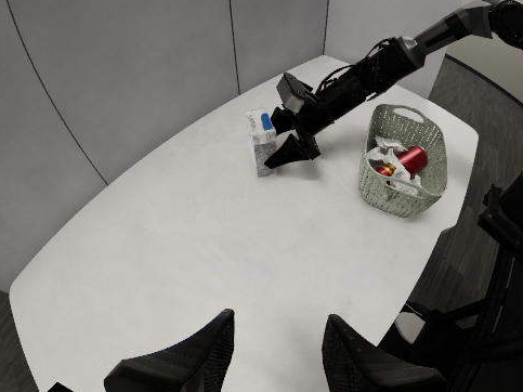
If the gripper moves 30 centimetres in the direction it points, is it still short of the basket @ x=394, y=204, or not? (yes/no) no
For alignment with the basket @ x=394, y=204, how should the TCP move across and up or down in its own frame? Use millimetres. 184 millimetres right, 35 millimetres up
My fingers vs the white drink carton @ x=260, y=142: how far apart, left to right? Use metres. 0.033 metres left
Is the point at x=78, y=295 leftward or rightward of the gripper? left
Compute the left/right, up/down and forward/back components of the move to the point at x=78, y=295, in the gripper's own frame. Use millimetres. 361 millimetres left, 124 millimetres down, 182 millimetres forward
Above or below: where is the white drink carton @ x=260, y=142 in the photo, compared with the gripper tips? above
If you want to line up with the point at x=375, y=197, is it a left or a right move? right
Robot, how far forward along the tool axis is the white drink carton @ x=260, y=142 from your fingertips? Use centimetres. 27.3 centimetres
